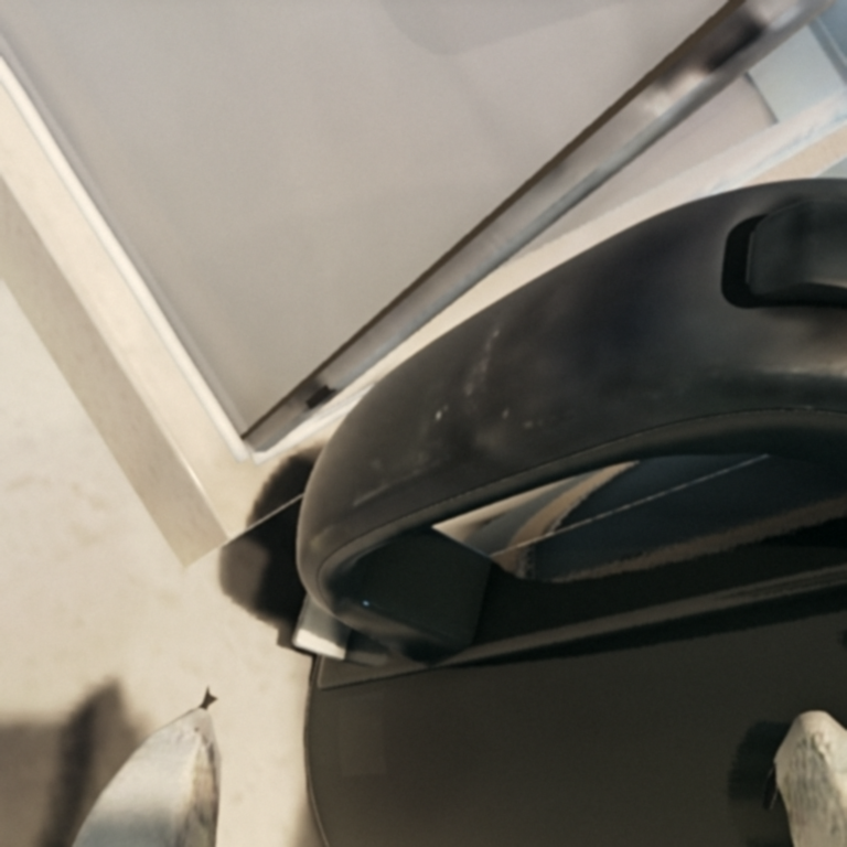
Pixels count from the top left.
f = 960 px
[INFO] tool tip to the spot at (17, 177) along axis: 17.2 cm
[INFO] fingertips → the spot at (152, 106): 16.6 cm
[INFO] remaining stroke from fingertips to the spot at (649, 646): 4.8 cm
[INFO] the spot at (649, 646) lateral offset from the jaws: right 3.3 cm
